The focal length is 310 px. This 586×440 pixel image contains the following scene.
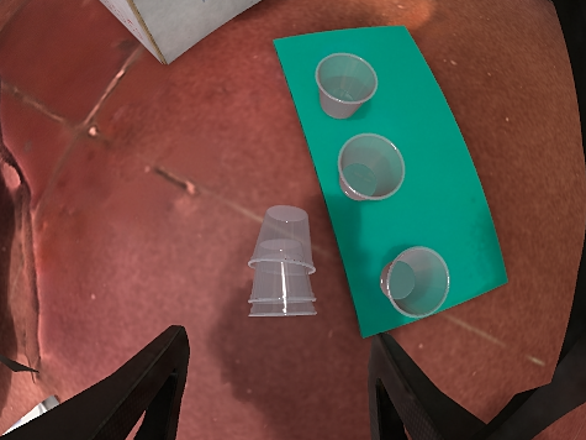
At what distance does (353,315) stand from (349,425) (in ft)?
0.280

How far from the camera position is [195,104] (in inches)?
8.71

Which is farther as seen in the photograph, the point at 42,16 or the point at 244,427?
the point at 42,16

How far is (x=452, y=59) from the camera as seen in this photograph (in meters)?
0.238

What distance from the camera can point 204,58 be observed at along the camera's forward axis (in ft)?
0.748

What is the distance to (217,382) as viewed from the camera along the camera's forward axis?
0.628 ft

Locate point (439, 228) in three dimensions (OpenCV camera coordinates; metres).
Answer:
(0.106, 0.006, 0.207)

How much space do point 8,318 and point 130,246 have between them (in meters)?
0.159

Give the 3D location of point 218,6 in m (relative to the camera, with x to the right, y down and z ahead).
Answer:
(-0.060, -0.178, 0.211)

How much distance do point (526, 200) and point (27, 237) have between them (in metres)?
0.439

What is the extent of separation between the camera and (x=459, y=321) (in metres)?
0.203

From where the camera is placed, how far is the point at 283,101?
0.223 meters

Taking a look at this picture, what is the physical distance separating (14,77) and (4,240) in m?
0.191

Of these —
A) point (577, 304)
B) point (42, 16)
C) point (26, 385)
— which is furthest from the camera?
point (42, 16)

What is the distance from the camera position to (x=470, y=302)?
0.675 feet

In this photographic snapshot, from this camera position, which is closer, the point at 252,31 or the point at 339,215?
the point at 339,215

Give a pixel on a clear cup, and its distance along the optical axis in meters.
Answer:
(428, 284), 0.184 meters

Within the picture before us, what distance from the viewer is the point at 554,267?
0.696 feet
